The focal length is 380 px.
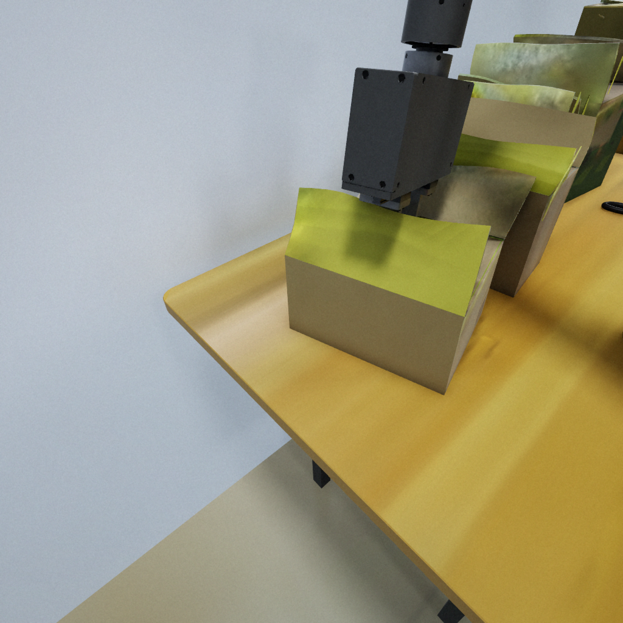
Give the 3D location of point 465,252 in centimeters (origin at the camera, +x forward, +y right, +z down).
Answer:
(30.7, 12.3, -4.7)

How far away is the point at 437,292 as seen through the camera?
1.073ft

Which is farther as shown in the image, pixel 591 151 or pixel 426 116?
pixel 591 151

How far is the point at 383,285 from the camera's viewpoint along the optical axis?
35.2cm

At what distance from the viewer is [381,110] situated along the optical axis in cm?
26.7

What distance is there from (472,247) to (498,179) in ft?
0.591

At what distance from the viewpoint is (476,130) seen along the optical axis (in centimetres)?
53.3

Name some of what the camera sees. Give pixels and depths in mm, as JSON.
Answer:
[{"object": "open brown box", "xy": [399, 321], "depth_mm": 364}]

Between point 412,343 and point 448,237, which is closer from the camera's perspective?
point 448,237

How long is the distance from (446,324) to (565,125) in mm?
339

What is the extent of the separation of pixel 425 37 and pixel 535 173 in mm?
221

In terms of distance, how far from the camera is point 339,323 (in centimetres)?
41.4

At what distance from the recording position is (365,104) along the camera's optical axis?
27.1 cm

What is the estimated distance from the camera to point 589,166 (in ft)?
2.204

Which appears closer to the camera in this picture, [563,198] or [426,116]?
[426,116]

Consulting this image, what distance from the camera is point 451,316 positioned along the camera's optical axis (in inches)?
12.85

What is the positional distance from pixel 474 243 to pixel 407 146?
0.091 metres

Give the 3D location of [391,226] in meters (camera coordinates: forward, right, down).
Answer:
(0.342, 0.071, -0.075)
